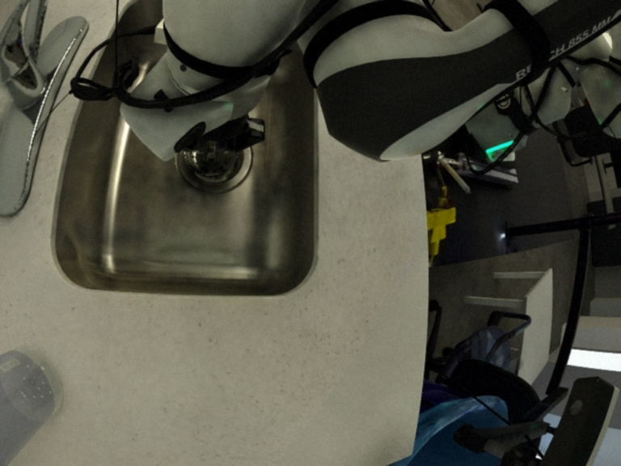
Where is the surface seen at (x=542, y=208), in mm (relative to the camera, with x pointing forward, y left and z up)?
(773, -870, 92)

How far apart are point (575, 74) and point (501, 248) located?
1.568ft

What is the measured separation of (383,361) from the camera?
0.285 metres

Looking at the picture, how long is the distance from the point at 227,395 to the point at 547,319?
1.907 metres

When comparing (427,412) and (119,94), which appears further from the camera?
(427,412)

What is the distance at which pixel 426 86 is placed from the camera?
10.9cm

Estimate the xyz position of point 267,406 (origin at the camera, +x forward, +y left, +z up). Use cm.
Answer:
(23.2, 4.3, -17.1)

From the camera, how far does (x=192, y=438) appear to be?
0.657 ft

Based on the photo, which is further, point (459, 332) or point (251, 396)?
point (459, 332)

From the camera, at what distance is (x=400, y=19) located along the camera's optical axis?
109mm

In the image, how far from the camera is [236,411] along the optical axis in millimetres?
221

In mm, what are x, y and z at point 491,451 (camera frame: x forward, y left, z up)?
(165, -175, -211)

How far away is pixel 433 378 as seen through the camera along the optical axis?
139.1 centimetres

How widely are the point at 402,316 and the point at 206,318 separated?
0.214 m

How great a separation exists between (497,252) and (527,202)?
296 mm

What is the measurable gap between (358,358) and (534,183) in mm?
965

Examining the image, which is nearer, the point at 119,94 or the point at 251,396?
the point at 119,94

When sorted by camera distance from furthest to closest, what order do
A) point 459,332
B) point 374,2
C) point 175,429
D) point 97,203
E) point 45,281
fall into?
1. point 459,332
2. point 97,203
3. point 175,429
4. point 45,281
5. point 374,2

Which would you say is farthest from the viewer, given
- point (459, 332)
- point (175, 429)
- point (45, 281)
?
point (459, 332)

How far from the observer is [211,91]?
0.155 m

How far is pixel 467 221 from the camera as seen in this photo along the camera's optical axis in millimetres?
567

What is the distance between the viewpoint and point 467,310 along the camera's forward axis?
1.545 metres
